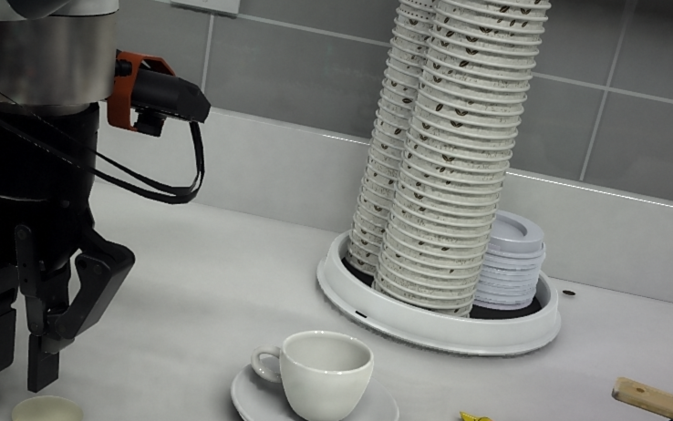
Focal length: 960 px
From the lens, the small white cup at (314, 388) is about 63.0cm away.
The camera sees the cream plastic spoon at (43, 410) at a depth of 61.4cm.
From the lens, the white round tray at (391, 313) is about 81.3cm away.
